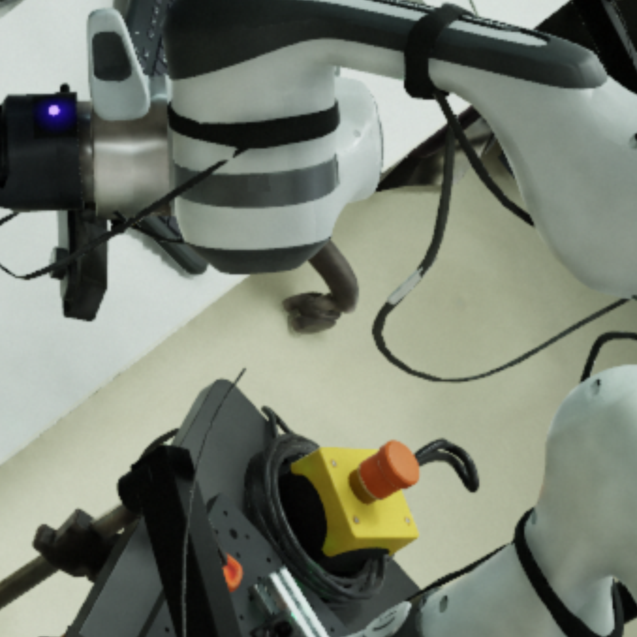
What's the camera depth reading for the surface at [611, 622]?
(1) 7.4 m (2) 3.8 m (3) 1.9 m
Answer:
3
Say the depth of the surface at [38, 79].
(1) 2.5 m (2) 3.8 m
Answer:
1
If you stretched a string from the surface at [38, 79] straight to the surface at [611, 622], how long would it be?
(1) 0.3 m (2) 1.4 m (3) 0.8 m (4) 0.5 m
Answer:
3
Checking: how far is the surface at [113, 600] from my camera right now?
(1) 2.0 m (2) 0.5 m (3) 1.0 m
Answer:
1
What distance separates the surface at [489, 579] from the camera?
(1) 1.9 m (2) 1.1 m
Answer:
1
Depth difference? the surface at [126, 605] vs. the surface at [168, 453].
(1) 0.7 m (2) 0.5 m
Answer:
1
